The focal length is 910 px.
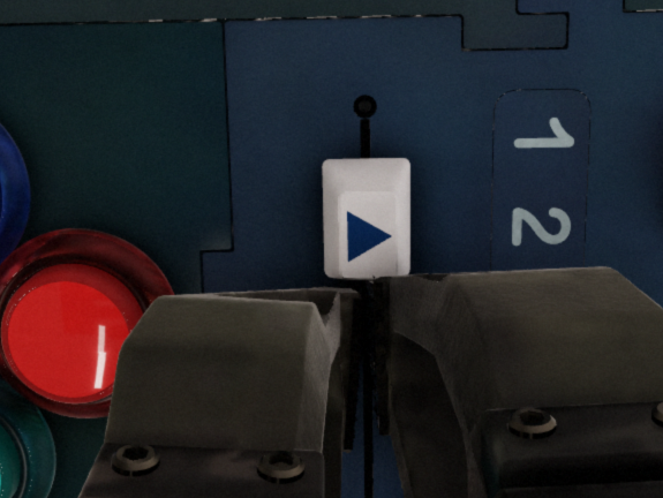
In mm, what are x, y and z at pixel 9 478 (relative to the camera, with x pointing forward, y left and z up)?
(154, 54, -39)

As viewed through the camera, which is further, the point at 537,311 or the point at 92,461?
the point at 92,461

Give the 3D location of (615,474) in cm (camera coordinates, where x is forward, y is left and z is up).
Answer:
(6.8, -2.1, -1.7)

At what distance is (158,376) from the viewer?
3.19 inches

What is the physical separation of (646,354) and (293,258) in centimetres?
7.9

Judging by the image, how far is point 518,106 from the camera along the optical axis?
0.14 metres

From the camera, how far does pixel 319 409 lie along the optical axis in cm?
8.4

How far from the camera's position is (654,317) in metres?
0.08

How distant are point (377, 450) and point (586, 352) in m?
0.08

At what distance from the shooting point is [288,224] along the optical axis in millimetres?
150

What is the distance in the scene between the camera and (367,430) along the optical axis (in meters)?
0.16

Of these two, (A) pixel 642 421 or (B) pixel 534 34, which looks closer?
(A) pixel 642 421

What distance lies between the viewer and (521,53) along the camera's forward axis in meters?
0.14

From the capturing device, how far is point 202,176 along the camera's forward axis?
14.8cm

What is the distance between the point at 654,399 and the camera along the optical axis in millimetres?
76

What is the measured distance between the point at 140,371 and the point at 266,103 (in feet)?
0.24

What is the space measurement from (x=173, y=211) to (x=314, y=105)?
0.03 metres

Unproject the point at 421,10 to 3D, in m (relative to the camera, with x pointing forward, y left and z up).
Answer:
(0.141, -0.014, 0.037)

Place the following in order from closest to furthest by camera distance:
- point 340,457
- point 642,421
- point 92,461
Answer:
point 642,421 → point 340,457 → point 92,461

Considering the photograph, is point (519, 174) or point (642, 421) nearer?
point (642, 421)

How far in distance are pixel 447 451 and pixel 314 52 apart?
0.210ft

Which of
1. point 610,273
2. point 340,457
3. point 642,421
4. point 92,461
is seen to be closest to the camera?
point 642,421

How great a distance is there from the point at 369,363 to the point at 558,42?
0.06 m
